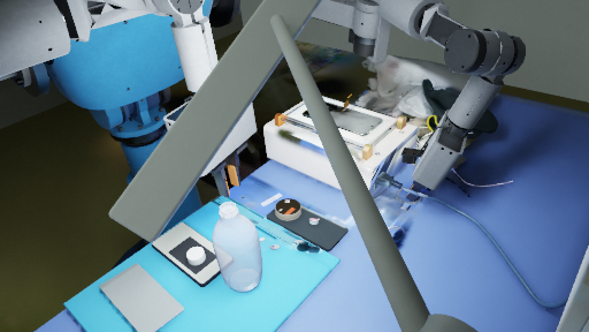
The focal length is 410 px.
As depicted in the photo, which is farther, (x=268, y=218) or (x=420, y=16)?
(x=268, y=218)

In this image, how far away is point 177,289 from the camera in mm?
657

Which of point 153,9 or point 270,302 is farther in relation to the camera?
point 270,302

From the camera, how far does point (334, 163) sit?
20.8 cm

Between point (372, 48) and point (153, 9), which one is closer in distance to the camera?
point (153, 9)

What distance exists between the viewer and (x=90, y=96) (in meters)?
0.669

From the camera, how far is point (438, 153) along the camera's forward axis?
64.9 centimetres

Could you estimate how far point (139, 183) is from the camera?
322 millimetres

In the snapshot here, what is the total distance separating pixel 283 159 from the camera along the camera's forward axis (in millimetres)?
892

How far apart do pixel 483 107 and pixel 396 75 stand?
40.7 centimetres

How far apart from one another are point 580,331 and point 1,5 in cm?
62.8

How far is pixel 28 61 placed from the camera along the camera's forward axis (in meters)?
0.384

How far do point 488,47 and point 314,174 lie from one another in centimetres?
41.2

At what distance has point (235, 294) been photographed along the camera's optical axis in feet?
2.101

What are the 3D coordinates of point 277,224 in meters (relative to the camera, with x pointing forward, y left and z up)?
(0.757, 0.031, -0.108)

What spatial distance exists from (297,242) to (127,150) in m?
0.436

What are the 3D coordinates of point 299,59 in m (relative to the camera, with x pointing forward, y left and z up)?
(0.289, -0.004, 0.075)
